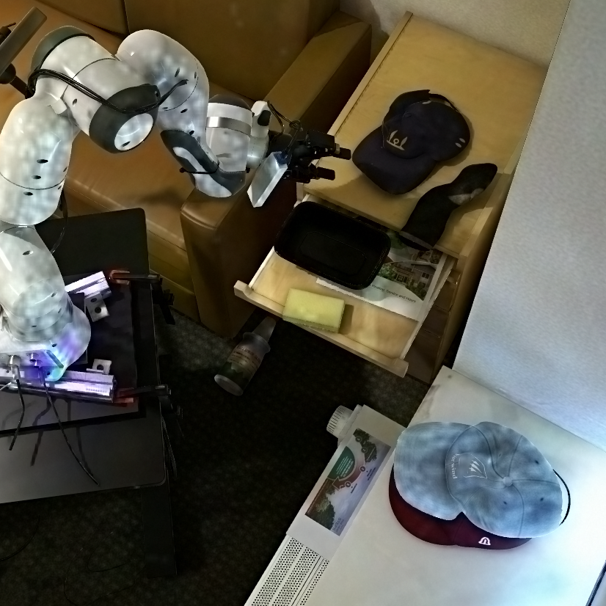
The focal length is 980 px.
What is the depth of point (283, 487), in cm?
251.0
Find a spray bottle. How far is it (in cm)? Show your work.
Pixel: (254, 351)
Edge pixels: (237, 344), (262, 359)
Size in pixels = √((262 − 237)² + (359 − 344)²) = 29 px
Physical size ≈ 7.9 cm
Depth = focal length × physical size ÷ size in pixels = 980 × 7.9 ÷ 29 = 267.0 cm
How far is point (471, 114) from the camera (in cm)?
216.8
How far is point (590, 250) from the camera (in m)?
1.300
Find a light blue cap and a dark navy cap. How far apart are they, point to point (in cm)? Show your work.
Light blue cap: at (488, 453), depth ≈ 162.1 cm
Dark navy cap: at (404, 131), depth ≈ 207.6 cm
Gap across the image ≈ 58.3 cm
Depth gap = 207.6 − 162.1 = 45.5 cm
Distance = √(gap across the image² + depth gap²) = √(58.3² + 45.5²) = 74.0 cm
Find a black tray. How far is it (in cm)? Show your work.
Pixel: (329, 257)
Edge pixels: (284, 222), (381, 267)
Size in pixels = √((381 − 284)² + (267 − 222)²) = 107 px
Physical size ≈ 22.4 cm
Depth = focal length × physical size ÷ size in pixels = 980 × 22.4 ÷ 107 = 205.2 cm
